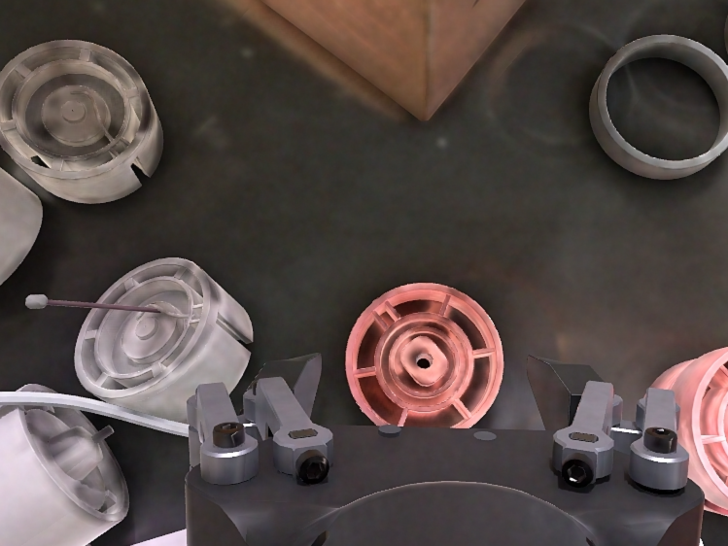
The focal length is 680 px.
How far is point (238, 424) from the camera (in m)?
0.12
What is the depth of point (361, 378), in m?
0.25
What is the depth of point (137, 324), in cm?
22.7
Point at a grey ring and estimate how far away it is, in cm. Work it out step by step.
Pixel: (619, 153)
Edges: (612, 159), (717, 54)
Apparent span = √((717 − 612)² + (159 − 54)²) = 148 px
Real span ≈ 5.9 cm
Depth = focal length × real span ÷ apparent span = 680 × 5.9 ÷ 148 = 27.1 cm
